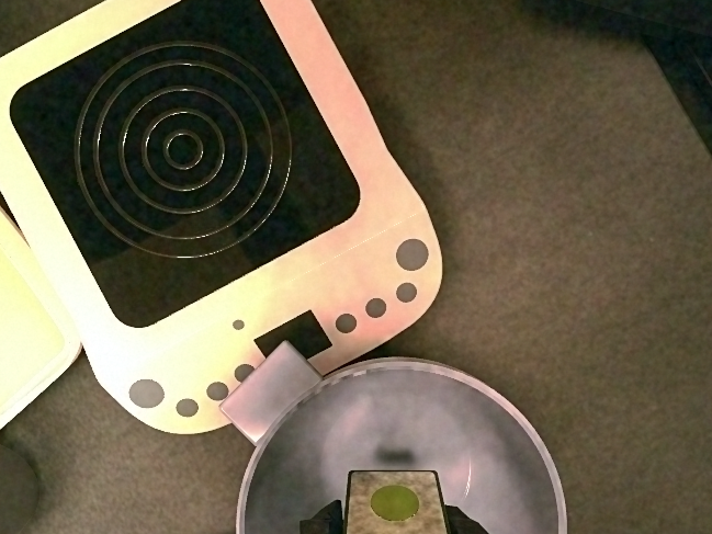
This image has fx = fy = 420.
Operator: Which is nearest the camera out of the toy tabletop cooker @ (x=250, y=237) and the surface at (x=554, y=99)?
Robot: toy tabletop cooker @ (x=250, y=237)
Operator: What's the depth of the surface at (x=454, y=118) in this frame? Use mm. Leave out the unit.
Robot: 200
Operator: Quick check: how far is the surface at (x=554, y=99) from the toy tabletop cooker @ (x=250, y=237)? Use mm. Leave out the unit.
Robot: 159
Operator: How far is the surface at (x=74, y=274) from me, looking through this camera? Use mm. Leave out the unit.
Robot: 176
